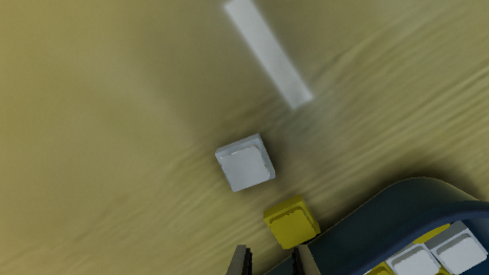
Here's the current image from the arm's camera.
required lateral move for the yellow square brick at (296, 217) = right
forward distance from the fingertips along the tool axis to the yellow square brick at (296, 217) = 6.0 centimetres
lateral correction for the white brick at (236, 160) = left
